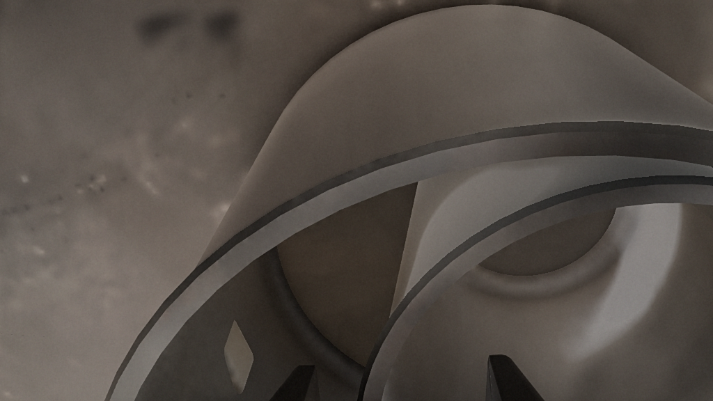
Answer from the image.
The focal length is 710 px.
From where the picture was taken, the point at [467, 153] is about 7cm away.
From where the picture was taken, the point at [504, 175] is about 11cm away.
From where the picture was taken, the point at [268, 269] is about 20cm away.
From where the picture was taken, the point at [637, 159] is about 10cm away.
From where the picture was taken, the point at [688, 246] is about 16cm away.
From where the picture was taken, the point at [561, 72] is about 10cm away.
